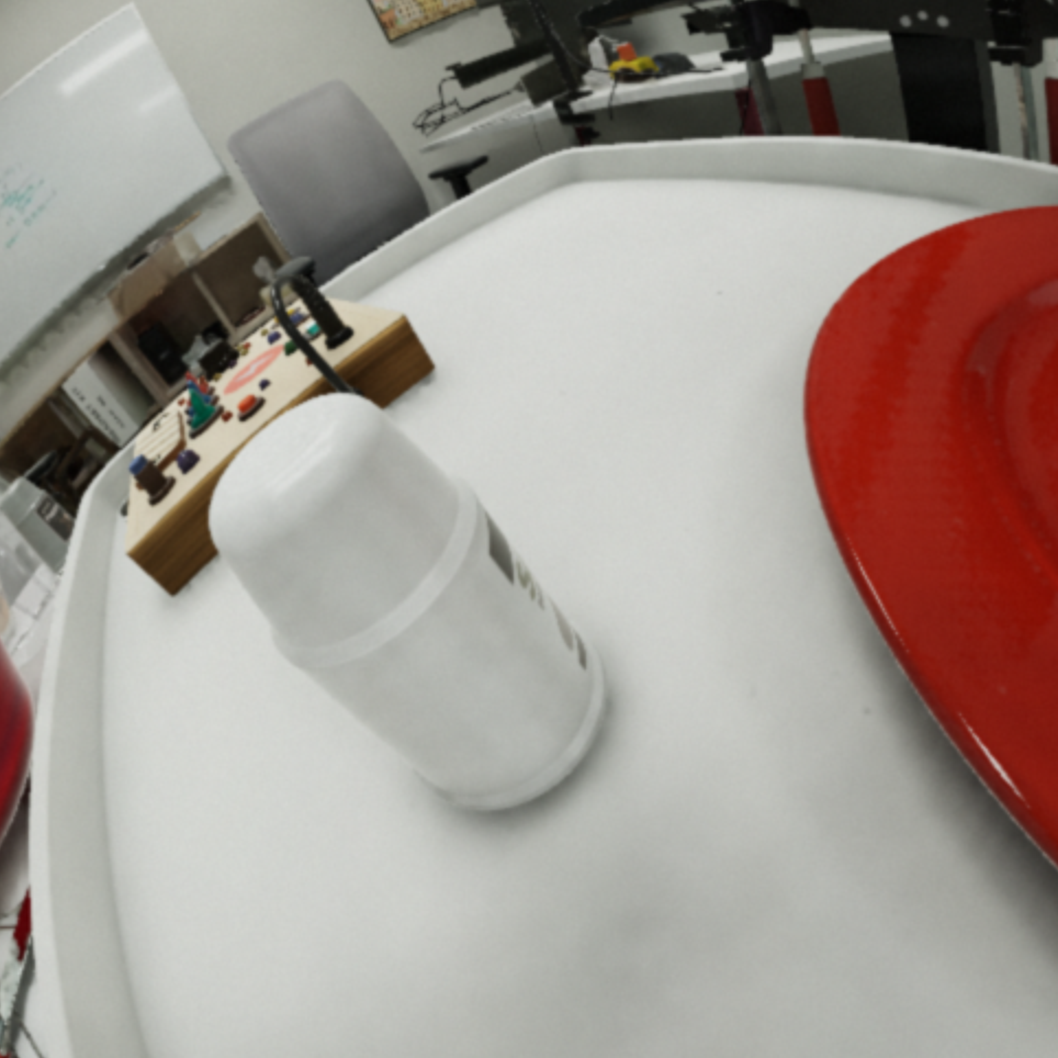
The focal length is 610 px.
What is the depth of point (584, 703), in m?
0.11
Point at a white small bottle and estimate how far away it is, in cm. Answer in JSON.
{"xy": [341, 558], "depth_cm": 6.9}
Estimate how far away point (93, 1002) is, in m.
0.09
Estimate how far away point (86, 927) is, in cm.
10.2
